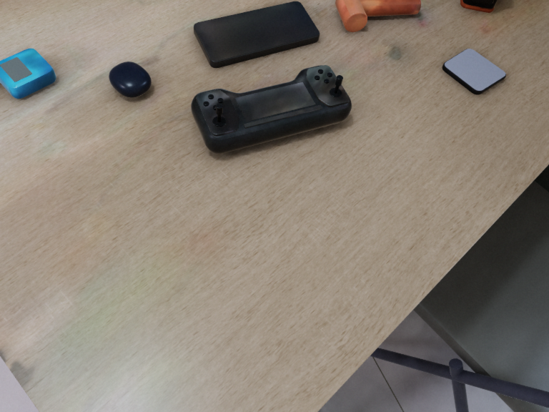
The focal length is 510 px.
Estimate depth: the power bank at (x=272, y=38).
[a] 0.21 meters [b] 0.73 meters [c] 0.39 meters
b

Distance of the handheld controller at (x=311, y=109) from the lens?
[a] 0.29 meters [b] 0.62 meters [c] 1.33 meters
b

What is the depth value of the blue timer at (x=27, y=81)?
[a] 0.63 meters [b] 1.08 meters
a

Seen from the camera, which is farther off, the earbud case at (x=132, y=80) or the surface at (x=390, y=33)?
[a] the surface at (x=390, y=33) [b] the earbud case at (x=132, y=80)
a

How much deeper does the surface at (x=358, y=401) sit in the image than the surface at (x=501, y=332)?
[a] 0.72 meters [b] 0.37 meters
b

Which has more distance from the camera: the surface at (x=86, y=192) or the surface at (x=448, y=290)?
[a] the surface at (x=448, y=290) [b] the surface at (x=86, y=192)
a

